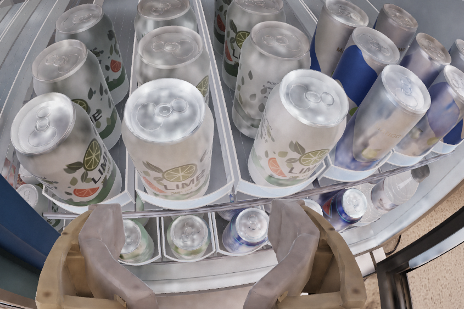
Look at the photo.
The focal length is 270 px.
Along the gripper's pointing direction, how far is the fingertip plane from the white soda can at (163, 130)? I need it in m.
0.030 m
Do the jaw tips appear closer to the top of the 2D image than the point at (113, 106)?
no
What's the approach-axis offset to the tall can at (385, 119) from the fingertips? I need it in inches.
1.6 in
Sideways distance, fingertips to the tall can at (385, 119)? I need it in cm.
right: 15.3 cm
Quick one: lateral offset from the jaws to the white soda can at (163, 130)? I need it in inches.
left: 0.8 in
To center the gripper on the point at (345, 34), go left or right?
right
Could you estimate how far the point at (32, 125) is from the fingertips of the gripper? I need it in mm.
132 mm
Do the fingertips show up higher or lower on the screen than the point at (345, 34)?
lower
